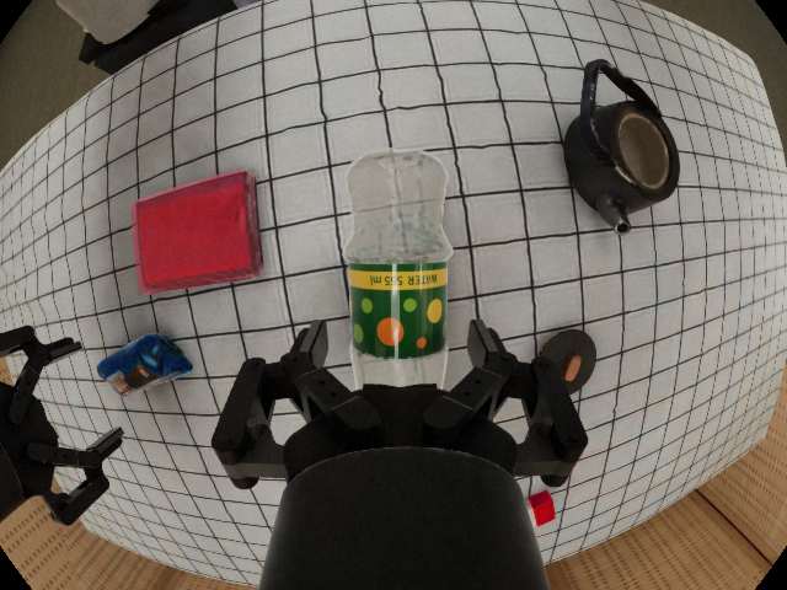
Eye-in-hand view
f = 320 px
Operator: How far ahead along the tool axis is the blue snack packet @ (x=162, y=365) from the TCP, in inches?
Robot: 0.4in
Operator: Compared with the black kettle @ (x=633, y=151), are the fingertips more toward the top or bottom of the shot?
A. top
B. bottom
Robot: B.
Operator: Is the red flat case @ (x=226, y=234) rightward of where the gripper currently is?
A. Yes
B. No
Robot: B.
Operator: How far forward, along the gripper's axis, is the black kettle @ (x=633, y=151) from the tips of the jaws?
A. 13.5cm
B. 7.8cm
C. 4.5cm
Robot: B.
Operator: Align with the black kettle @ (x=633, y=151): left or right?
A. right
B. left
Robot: A.
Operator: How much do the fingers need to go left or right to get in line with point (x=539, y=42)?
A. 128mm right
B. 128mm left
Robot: A.
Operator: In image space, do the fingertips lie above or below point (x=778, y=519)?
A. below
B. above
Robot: B.
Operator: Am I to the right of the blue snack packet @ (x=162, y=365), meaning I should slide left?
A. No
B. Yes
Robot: B.
